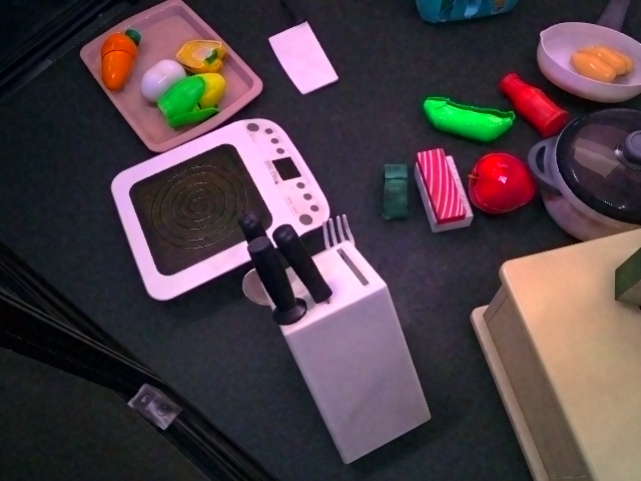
<question>In the actual world, point (121, 387) is how far from the striped block at (450, 203)?</question>
<answer>30.7 cm.</answer>
<question>Next, the distance between the toy kitchen knife at (301, 256) and point (551, 322).</question>
<answer>16.3 cm.</answer>
<question>Estimate the distance from the camera to the white knife block at (355, 372).</question>
<answer>32.2 cm.</answer>
<question>Check if the striped block at (450, 203) is closer to camera than the toy kitchen knife at (301, 256). Answer yes or no.</question>
<answer>No.</answer>
